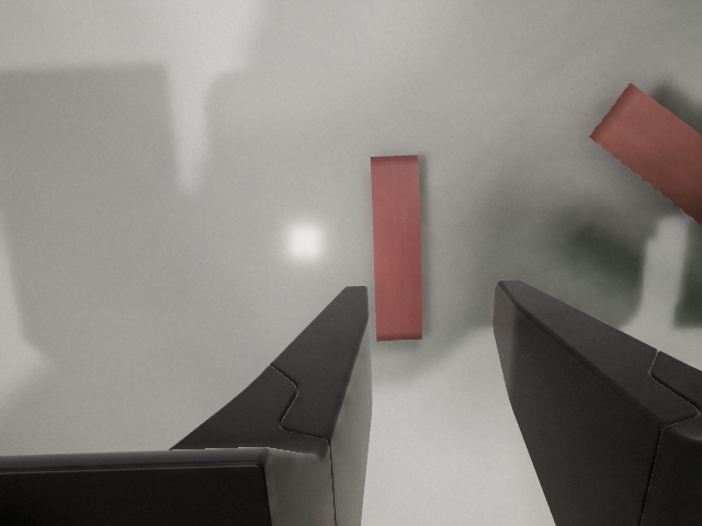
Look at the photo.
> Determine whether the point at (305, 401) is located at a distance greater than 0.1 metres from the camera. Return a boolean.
False
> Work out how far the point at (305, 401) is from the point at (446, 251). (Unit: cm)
Somewhere around 8.5 centimetres.
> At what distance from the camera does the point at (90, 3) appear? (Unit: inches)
5.1 inches or so.
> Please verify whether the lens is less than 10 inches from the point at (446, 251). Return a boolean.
True
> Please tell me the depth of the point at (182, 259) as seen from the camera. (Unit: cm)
Looks like 14.5 centimetres.
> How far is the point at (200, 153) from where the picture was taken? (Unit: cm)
Somewhere near 13.9 centimetres.
